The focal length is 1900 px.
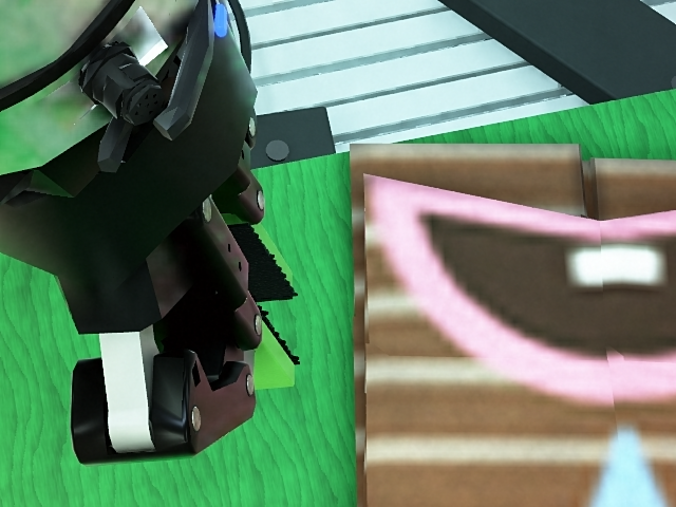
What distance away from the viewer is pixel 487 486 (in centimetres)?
59.2

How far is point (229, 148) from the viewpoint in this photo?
38.8 cm

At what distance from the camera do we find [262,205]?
48.5cm

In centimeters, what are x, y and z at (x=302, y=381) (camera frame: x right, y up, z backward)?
(-1.2, -4.2, -62.7)

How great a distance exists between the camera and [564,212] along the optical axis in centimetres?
65.0

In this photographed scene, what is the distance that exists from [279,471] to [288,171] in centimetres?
10.9

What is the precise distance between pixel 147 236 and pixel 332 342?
0.831ft

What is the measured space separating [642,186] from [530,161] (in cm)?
4.0

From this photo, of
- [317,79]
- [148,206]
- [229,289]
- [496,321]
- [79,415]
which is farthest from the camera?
[317,79]

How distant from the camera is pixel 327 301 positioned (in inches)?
25.21

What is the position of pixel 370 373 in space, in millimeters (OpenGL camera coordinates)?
(10, -38, -608)

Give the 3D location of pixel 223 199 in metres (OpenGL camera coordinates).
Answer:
(-0.028, 0.013, -0.468)

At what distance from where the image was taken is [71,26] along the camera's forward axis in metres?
0.314

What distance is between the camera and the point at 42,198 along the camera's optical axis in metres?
0.364

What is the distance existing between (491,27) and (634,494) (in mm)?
408

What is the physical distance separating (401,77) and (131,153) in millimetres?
596

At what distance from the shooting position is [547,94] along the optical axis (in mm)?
955

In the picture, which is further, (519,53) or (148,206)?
(519,53)

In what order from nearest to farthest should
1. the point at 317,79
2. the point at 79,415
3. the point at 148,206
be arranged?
the point at 148,206
the point at 79,415
the point at 317,79

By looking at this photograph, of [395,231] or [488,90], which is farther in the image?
[488,90]

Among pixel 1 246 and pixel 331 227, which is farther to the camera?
pixel 331 227

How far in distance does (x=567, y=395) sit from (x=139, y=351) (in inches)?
9.06

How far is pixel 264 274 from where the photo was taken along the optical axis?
50.9 centimetres
